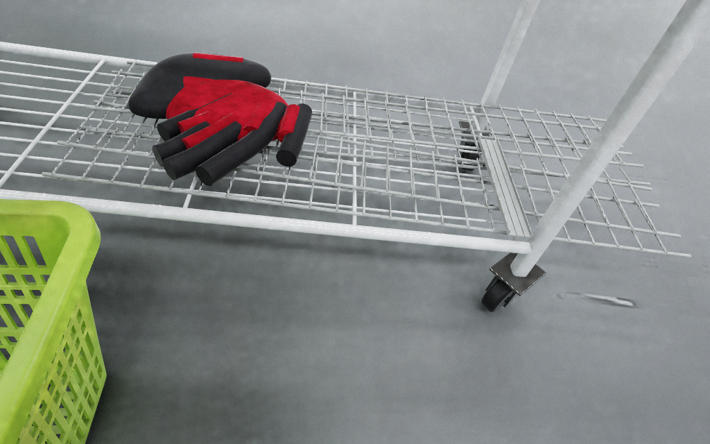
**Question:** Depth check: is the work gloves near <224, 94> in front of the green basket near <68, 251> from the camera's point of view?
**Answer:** no

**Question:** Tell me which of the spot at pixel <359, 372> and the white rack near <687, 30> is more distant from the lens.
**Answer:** the spot at pixel <359, 372>

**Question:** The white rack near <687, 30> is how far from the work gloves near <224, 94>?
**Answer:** around 15.8 inches

